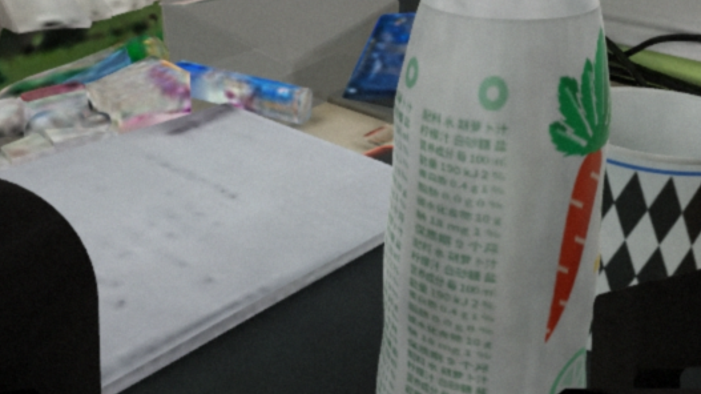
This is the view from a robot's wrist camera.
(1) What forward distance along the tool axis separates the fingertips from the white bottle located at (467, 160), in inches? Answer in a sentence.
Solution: Projected onto the approach axis, the distance from the fingertips to the white bottle located at (467, 160) comes to 4 in.
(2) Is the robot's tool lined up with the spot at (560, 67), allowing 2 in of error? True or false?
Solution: False.
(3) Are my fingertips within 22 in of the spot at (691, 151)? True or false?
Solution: True.
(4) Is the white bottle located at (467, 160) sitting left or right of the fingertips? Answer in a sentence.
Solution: To line up with the white bottle located at (467, 160), the gripper must shift right.
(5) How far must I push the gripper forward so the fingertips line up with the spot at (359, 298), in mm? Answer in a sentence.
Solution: Counting only the direction the gripper points, the spot at (359, 298) is ahead of the jaw tips by 247 mm.
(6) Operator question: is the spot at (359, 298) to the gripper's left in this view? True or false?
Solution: False.
